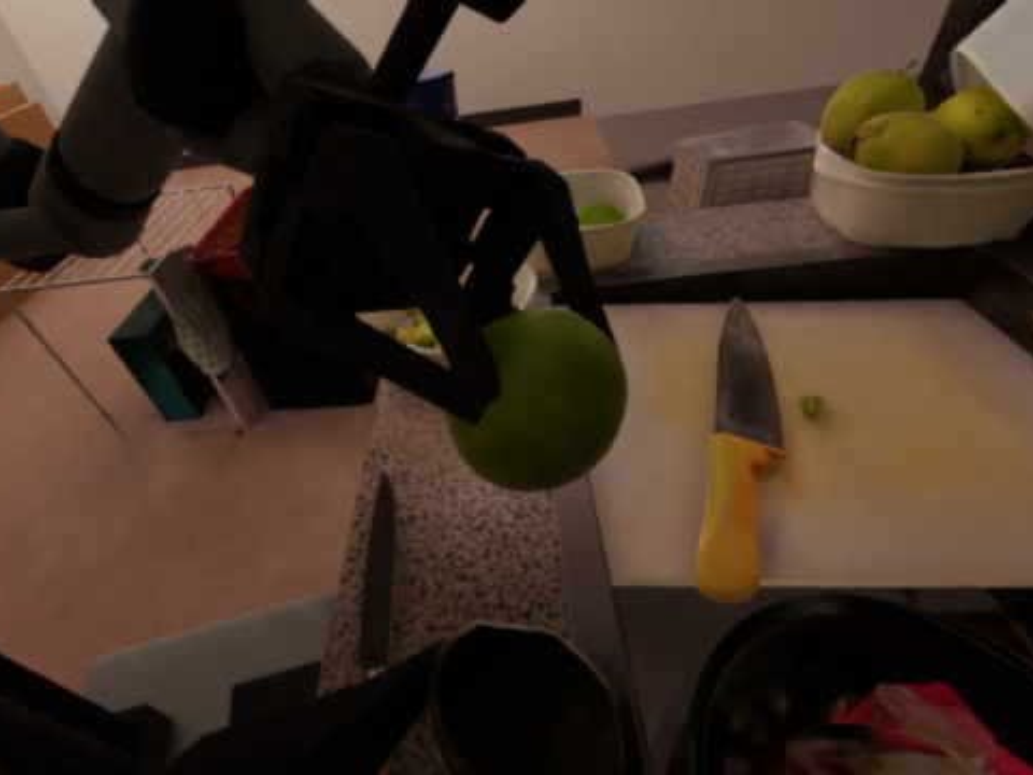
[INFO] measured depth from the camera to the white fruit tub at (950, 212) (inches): 16.6
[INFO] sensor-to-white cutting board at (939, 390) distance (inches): 14.9
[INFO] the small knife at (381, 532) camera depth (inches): 11.9
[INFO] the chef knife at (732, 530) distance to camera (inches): 11.0
